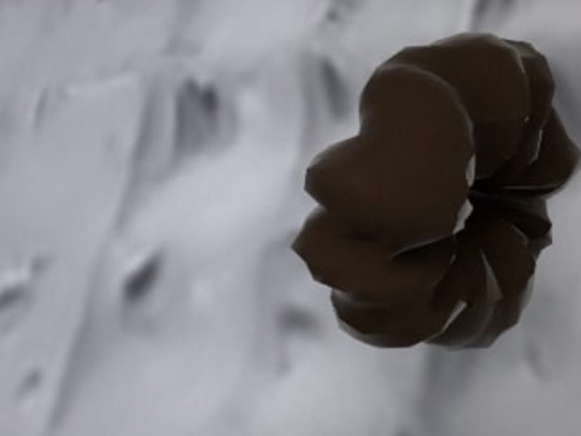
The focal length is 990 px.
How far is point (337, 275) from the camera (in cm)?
12.6
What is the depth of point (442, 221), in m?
0.124
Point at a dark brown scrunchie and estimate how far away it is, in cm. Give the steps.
Pixel: (430, 222)
Opposite edges: (373, 346), (496, 36)
Span in the image = sqrt((496 - 373)^2 + (346 - 36)^2) = 334 px
True span: about 4.5 cm
Depth = focal length * true span / span in the image = 990 * 4.5 / 334 = 13.3 cm
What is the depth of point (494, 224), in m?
0.147
